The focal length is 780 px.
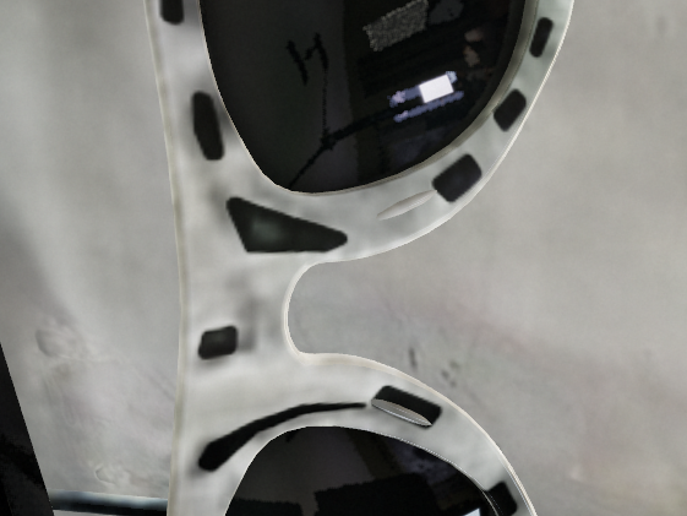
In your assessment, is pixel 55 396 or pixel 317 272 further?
pixel 55 396

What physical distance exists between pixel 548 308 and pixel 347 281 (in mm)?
69

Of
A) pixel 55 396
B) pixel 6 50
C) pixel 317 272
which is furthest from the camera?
pixel 55 396

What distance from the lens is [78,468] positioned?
1.250 feet

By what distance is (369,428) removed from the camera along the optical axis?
0.250 feet

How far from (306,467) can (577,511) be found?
21.6 centimetres

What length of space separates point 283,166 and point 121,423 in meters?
0.305

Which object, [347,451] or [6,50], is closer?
[347,451]

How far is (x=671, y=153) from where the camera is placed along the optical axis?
0.201 m

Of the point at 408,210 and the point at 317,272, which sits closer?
the point at 408,210

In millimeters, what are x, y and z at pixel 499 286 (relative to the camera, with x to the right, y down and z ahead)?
(49, 9, 240)

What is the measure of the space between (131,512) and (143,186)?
0.144 meters

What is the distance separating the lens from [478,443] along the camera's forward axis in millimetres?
79

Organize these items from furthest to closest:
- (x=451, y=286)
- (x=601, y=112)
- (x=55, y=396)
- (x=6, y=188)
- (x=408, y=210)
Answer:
1. (x=55, y=396)
2. (x=6, y=188)
3. (x=451, y=286)
4. (x=601, y=112)
5. (x=408, y=210)

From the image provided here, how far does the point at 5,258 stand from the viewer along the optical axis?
339mm

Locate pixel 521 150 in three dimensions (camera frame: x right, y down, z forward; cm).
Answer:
(5.1, -3.1, 21.9)

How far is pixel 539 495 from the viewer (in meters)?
0.267

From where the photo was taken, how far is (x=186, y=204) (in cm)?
7.0

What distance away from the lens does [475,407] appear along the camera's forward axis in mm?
263

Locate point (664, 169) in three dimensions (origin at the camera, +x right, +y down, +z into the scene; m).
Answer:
(0.087, -0.024, 0.203)

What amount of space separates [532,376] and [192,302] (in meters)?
0.197

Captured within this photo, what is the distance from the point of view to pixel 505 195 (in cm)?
22.7

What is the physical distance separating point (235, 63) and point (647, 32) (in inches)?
6.02
